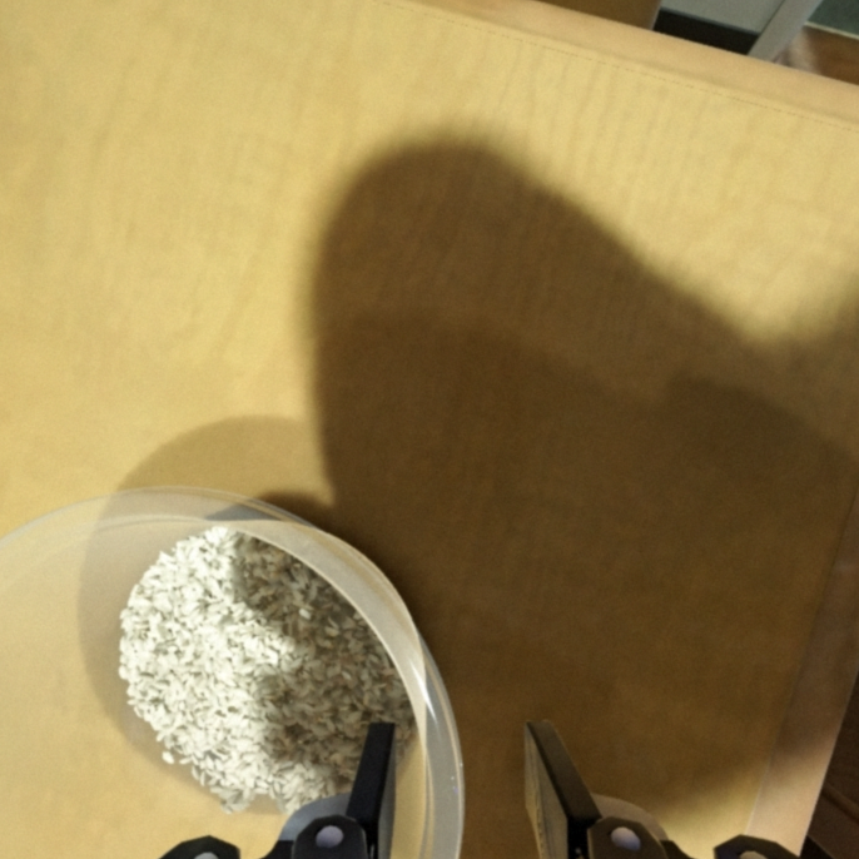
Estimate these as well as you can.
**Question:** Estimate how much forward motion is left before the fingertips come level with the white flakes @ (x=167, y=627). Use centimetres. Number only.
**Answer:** 4.5

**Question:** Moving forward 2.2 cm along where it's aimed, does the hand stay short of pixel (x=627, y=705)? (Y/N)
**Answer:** Y

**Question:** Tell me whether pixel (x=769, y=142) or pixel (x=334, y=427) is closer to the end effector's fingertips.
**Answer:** pixel (x=334, y=427)

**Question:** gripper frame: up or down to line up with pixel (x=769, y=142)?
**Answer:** up

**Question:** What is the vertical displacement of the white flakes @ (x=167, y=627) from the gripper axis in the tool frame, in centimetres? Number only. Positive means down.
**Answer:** -2.1

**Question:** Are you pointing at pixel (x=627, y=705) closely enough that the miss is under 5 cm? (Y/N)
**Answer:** N

